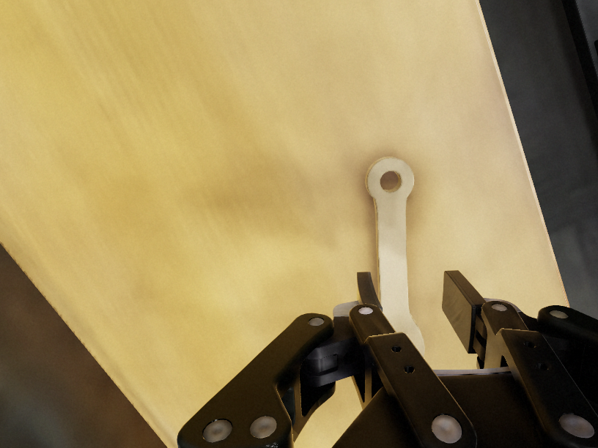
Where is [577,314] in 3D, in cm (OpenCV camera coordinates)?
(9.5, 3.2, 10.3)

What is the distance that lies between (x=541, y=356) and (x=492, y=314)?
0.103 ft

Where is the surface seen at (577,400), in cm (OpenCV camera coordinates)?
(6.0, 3.9, 6.4)

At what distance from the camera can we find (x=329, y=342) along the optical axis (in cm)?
11.2

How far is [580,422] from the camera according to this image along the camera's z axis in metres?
0.059

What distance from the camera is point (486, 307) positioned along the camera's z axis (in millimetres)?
115

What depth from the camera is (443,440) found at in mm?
58

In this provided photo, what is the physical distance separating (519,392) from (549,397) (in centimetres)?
1.1

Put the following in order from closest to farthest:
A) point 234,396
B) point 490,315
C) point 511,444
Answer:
point 511,444, point 234,396, point 490,315

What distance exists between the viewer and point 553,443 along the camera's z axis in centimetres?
5.7

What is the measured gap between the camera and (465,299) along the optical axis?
0.127 m

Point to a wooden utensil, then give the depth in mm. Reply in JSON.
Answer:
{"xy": [390, 258], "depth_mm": 202}

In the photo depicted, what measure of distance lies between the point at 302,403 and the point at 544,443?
6.9 centimetres

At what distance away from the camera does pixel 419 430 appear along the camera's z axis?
2.43 inches

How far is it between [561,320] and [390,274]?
108 millimetres

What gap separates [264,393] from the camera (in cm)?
8.3

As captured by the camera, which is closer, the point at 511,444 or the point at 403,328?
the point at 511,444
